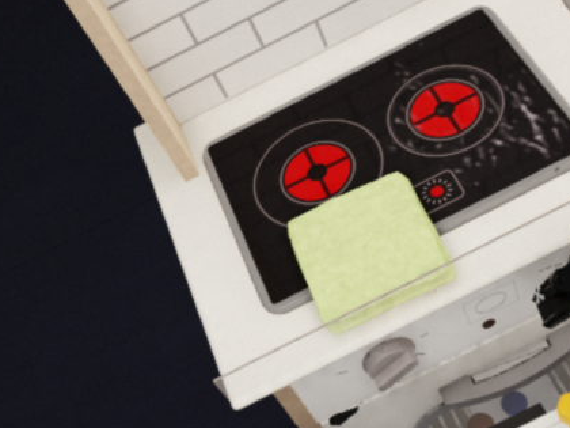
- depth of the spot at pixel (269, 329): 0.797 meters
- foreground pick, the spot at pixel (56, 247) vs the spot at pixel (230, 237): the spot at pixel (230, 237)
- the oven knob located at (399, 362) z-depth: 0.792 meters
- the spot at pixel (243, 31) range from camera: 0.904 meters
